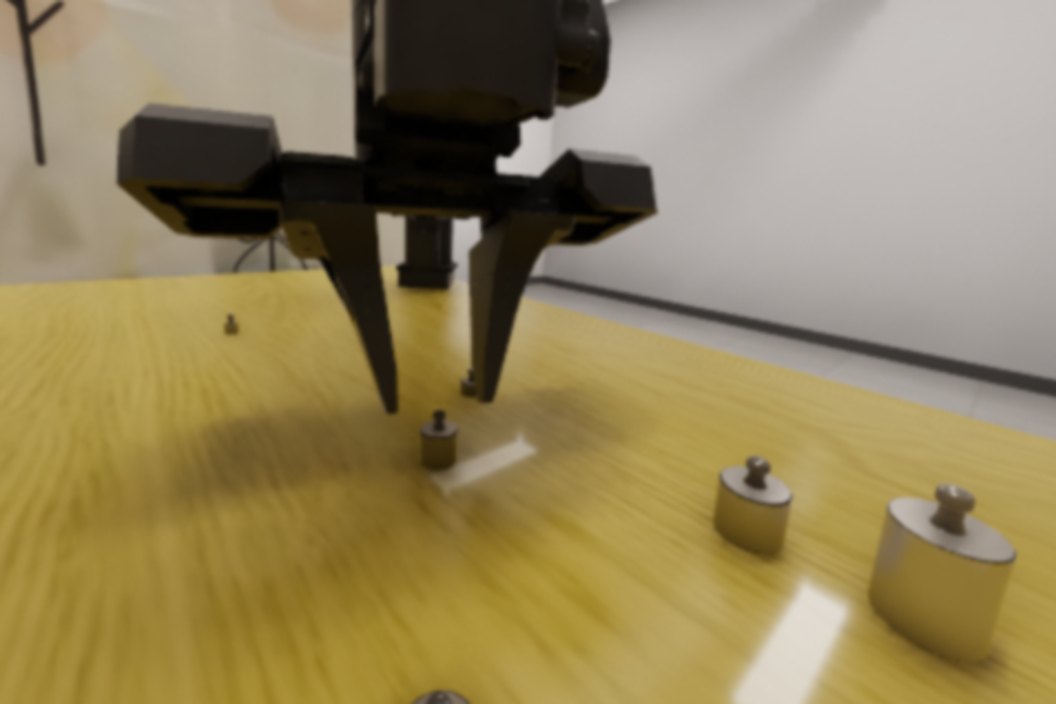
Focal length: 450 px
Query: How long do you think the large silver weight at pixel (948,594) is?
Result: 3.9 centimeters
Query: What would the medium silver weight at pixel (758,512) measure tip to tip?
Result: 2.8 centimeters
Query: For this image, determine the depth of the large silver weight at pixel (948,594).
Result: 10.4 centimeters
